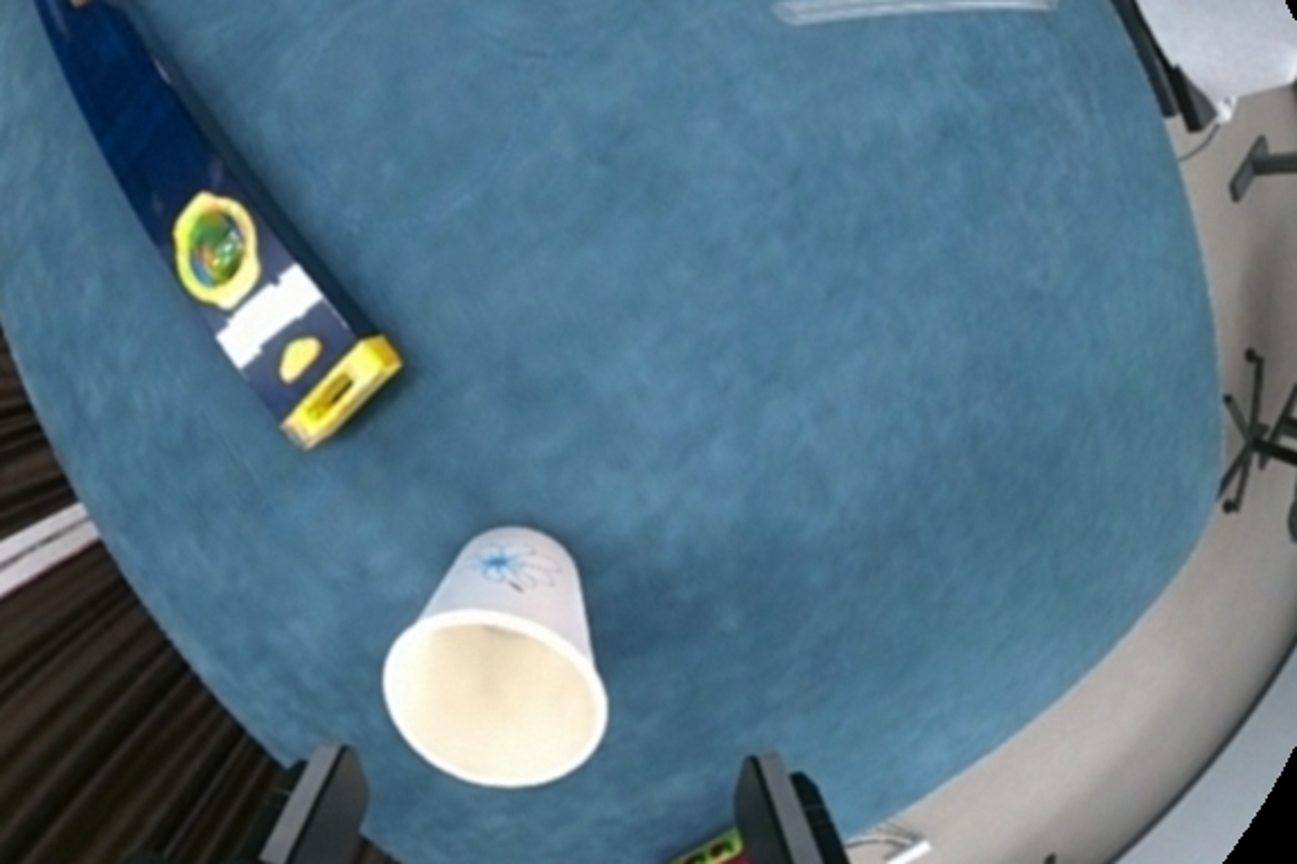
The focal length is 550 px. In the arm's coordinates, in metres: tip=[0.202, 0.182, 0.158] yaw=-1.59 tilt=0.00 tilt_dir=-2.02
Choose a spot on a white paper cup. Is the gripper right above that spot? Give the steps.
White paper cup: pixel (501, 639)
Going straight down, the gripper lands at: (561, 554)
Error right in the picture ≈ -0.026 m
Error up in the picture ≈ -0.043 m
Picture right, in the arm's axes = (cos(yaw), sin(yaw)) = (cos(-1.59), sin(-1.59)) = (-0.019, -1.000)
Picture up, in the arm's axes = (-sin(yaw), cos(yaw)) = (1.000, -0.019)
Move = error right × picture right + error up × picture up = -0.026 × (-0.019, -1.000) + (-0.043) × (1.000, -0.019) = (-0.043, 0.027) m
New position = tip + move = (0.202, 0.182) + (-0.043, 0.027) = (0.159, 0.209) m
Distance to move = √((-0.043)² + 0.027²) = 0.051 m
Lined up (within 0.02 m)? 0.051 ≥ 0.02, so no
